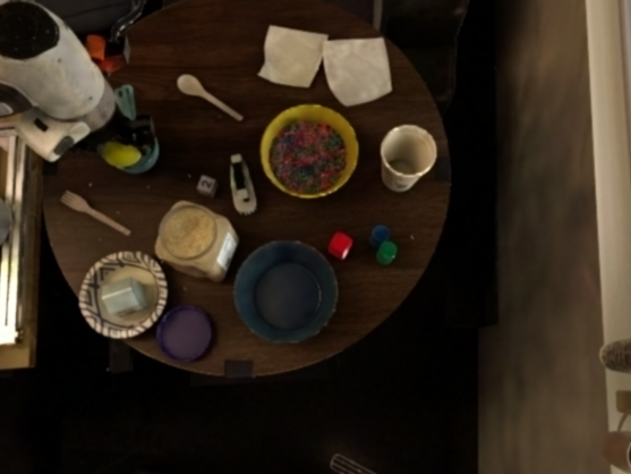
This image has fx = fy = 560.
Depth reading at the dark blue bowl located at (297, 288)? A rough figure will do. The dark blue bowl located at (297, 288) sits about 100 cm away.
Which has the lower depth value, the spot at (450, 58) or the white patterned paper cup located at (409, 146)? It's the white patterned paper cup located at (409, 146).
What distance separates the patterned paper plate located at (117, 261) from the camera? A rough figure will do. It's roughly 99 cm from the lens.
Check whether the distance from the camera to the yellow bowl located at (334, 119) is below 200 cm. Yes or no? Yes.
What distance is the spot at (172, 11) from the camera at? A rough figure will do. Estimated at 114 cm.
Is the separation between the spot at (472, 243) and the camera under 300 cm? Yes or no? Yes.
